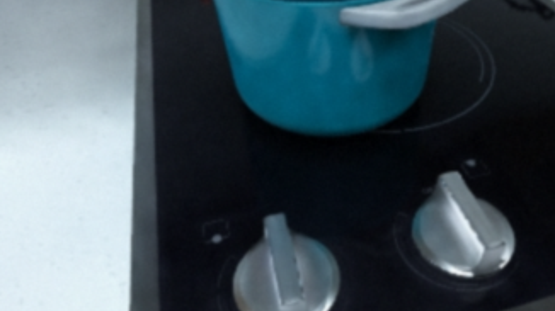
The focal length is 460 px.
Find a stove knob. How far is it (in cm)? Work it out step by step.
Position in the image: (268, 276)
Opposite edges: (244, 256), (333, 302)
Span in the image = √((333 - 244)² + (302 - 256)²) = 100 px
Real span ≈ 4.0 cm
Depth = focal length · real span / span in the image = 460 · 4.0 / 100 = 18.4 cm
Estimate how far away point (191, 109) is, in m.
0.264
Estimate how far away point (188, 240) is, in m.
0.199
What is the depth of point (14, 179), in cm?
23.5
